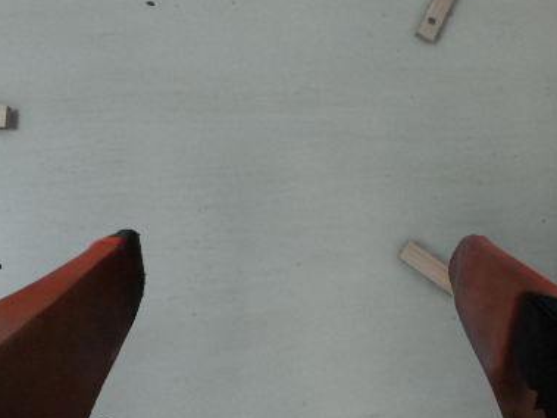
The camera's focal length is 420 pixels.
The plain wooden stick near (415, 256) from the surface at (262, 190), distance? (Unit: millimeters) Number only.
135
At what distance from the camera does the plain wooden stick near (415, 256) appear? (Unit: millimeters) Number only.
338
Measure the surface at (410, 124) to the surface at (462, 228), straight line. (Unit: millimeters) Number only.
100
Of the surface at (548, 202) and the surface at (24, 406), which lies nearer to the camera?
surface at (24, 406)
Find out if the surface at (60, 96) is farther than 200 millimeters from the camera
yes
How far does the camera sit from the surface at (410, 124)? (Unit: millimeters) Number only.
362
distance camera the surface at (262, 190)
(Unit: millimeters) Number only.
340
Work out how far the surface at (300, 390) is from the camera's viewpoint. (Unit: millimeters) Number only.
323
